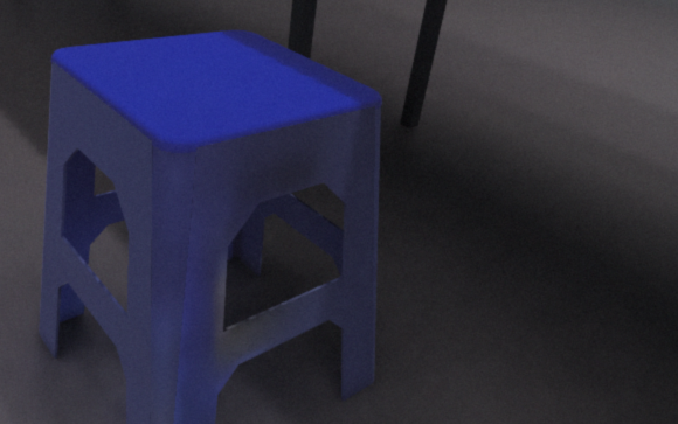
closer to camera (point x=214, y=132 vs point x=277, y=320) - point x=214, y=132
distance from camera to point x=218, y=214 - 23.6 inches
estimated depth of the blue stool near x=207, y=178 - 22.6 inches
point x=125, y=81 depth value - 25.4 inches
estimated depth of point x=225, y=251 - 24.6 inches
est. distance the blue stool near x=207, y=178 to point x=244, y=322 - 7.8 inches
